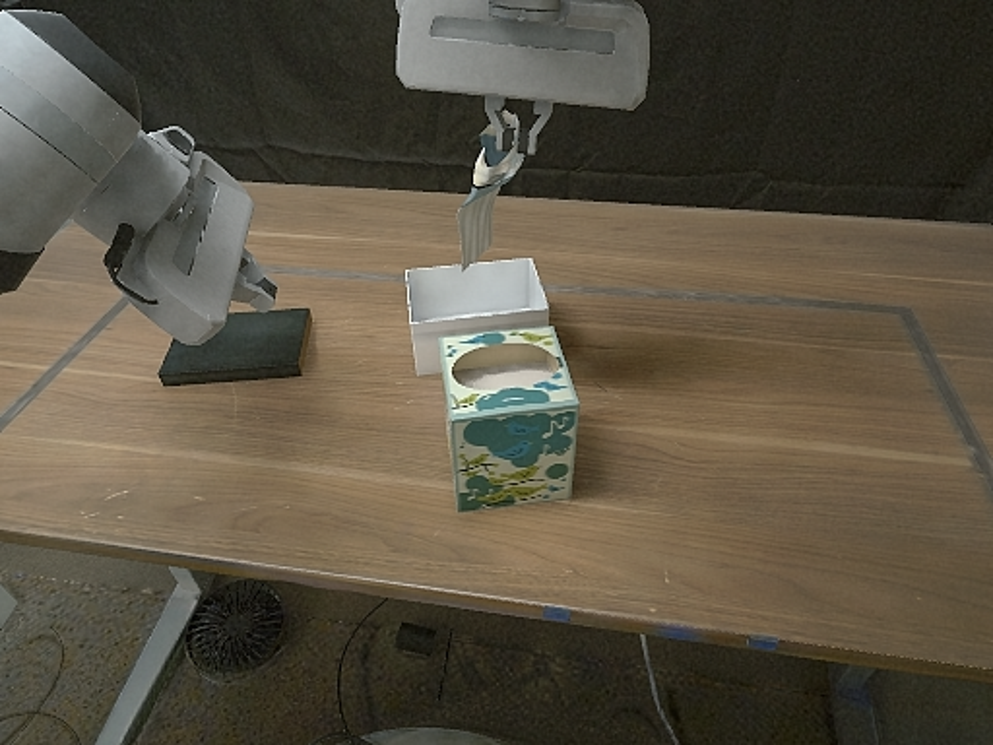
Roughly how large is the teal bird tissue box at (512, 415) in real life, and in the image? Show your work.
Real size ≈ 16.7 cm
Edges: (503, 329), (522, 503)
Size in the image = sqrt((522 - 503)^2 + (503 - 329)^2) = 175 px
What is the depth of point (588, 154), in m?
1.061
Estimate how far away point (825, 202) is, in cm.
105.5
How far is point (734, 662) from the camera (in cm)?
140.1
